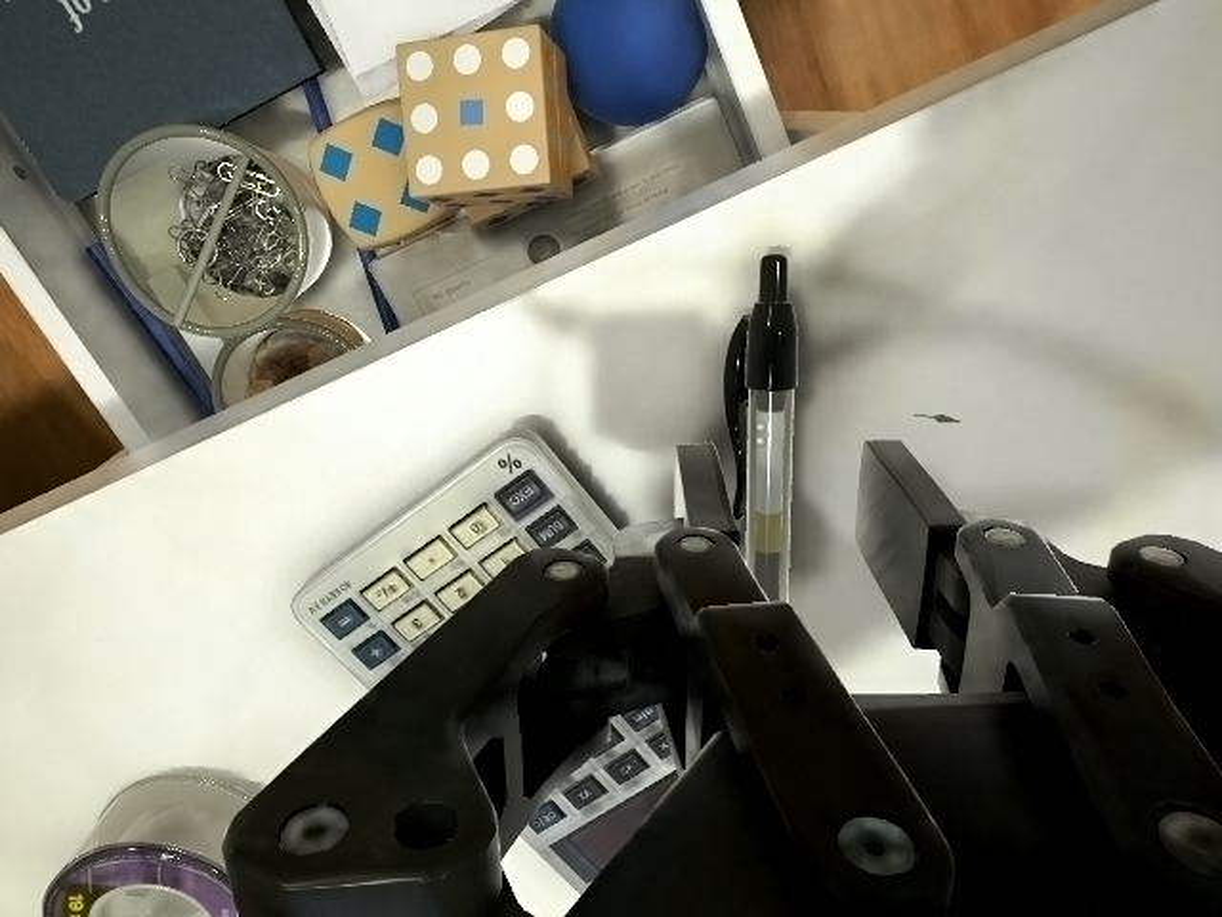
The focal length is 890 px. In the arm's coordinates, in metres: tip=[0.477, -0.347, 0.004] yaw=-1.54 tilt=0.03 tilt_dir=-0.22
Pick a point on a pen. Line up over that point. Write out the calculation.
Pen: at (764, 490)
Spot straight below the gripper: (764, 448)
Offset right in the image ≈ 0.000 m
Offset up in the image ≈ -0.009 m
Image right, in the arm's axes = (cos(yaw), sin(yaw)) = (cos(-1.54), sin(-1.54)) = (0.031, -1.000)
Image up, in the arm's axes = (-sin(yaw), cos(yaw)) = (1.000, 0.031)
Move = offset right × image right + offset up × image up = 0.000 × (0.031, -1.000) + (-0.009) × (1.000, 0.031) = (-0.009, 0.000) m
Target = tip + move = (0.477, -0.347) + (-0.009, 0.000) = (0.468, -0.347) m
Distance to move = √((-0.009)² + 0.000²) = 0.009 m
Lined up before the move (within 0.02 m)? 0.009 < 0.02, so yes
